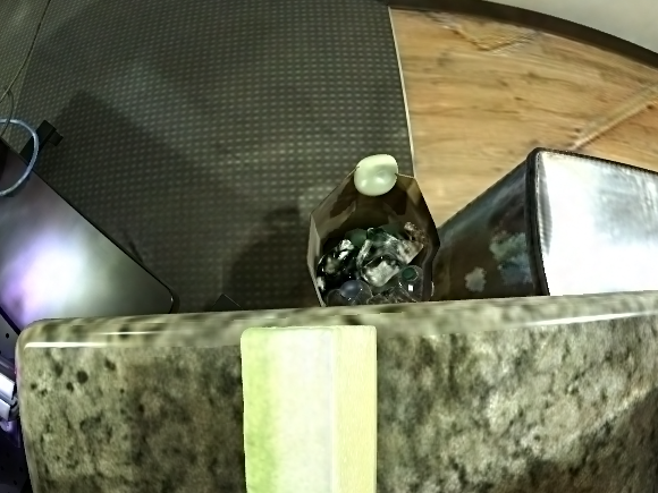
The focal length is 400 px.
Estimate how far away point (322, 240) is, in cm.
107.8
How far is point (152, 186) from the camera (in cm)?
114.5
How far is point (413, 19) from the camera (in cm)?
118.7
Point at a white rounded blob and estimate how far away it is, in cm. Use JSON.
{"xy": [372, 169], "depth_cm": 74.6}
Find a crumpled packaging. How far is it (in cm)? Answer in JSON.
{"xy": [376, 275], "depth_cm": 77.6}
